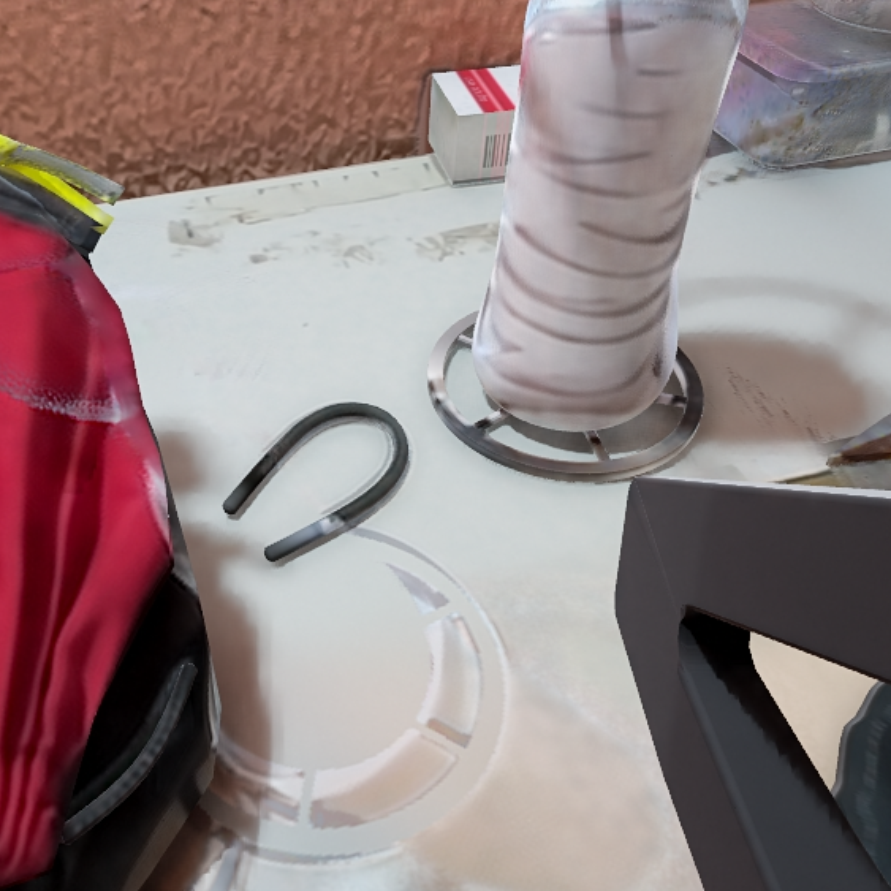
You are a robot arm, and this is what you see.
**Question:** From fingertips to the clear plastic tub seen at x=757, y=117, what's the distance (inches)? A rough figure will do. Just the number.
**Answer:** 15

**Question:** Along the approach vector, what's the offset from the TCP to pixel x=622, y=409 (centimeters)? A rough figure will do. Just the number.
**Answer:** 17

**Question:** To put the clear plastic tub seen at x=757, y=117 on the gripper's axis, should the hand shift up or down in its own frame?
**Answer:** up

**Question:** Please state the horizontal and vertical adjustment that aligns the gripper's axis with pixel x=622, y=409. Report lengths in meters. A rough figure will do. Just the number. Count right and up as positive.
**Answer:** [0.10, -0.05]

